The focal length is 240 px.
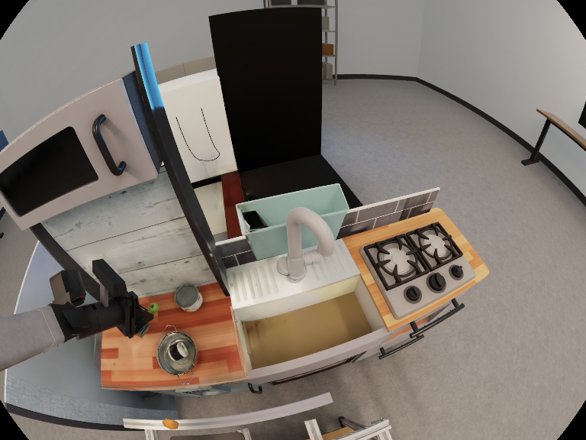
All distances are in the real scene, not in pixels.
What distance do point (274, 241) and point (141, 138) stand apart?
0.329 meters

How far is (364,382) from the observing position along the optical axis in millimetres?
774

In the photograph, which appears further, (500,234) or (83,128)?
(500,234)

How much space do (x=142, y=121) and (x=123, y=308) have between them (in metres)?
0.332

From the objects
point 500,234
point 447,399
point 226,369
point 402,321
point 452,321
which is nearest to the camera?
point 226,369

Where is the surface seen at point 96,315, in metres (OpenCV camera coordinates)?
(-0.346, 0.167, 0.292)

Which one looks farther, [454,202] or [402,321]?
[454,202]

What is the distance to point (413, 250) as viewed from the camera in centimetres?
55.3

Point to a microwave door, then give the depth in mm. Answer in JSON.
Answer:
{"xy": [56, 180], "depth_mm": 209}

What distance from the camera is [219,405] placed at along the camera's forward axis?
723 millimetres

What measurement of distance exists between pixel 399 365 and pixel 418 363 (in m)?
0.092

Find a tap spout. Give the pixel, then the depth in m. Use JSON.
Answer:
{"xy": [307, 218], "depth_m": 0.369}

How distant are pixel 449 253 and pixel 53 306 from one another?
836 mm

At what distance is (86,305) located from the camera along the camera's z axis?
290mm

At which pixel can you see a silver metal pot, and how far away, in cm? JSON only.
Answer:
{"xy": [182, 365], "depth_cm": 40.7}

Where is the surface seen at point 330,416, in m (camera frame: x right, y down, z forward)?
(0.146, 0.760, 0.687)

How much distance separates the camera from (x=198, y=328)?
0.472m

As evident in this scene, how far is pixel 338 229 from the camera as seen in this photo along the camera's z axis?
52.8cm

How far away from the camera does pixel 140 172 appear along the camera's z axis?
0.836 ft

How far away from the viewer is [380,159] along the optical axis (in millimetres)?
1838
